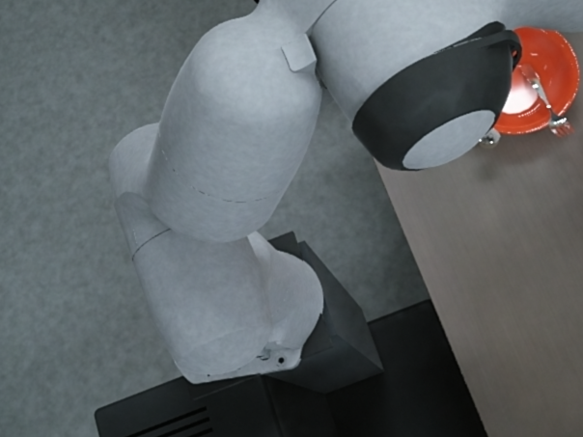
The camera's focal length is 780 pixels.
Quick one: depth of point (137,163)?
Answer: 71.0cm.
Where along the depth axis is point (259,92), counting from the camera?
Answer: 50.1cm.
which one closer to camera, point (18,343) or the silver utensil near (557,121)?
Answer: The silver utensil near (557,121).
